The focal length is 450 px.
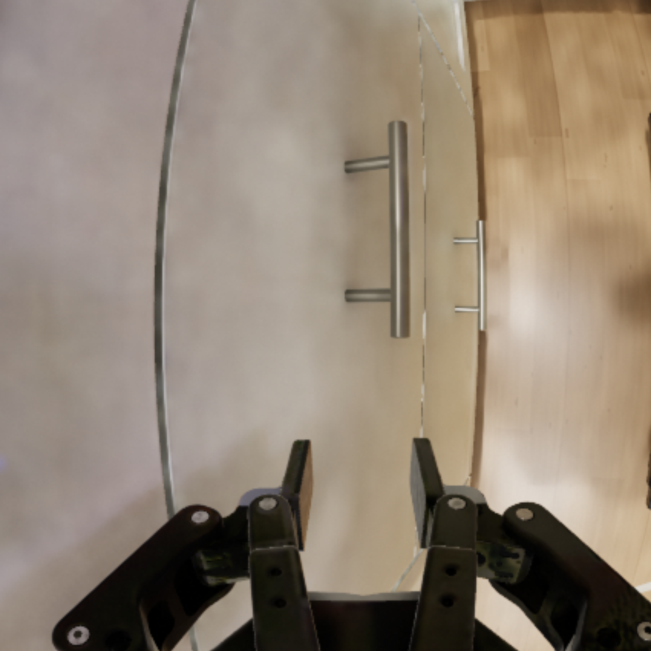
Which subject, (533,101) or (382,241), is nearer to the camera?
(382,241)

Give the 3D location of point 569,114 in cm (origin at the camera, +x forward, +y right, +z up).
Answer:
(68.1, 43.8, 41.0)

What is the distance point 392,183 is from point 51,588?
0.243m

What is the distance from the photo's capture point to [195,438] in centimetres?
15.5

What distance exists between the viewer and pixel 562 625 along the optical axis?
3.26 inches

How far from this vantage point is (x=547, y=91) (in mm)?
699

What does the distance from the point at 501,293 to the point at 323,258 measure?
600 millimetres

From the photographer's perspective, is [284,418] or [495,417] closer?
[284,418]

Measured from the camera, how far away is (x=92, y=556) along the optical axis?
11.1 cm

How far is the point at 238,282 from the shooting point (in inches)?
7.00

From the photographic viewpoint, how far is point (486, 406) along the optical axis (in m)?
0.761

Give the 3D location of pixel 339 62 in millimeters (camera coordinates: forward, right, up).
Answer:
(250, 6, 168)

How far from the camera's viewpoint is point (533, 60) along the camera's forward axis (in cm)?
70.8

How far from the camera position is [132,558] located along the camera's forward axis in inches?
3.63

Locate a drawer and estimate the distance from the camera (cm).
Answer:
[467,287], 58.8 cm

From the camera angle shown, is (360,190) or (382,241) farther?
(382,241)

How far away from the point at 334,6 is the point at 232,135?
6.11 inches

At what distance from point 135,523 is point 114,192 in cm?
10.5
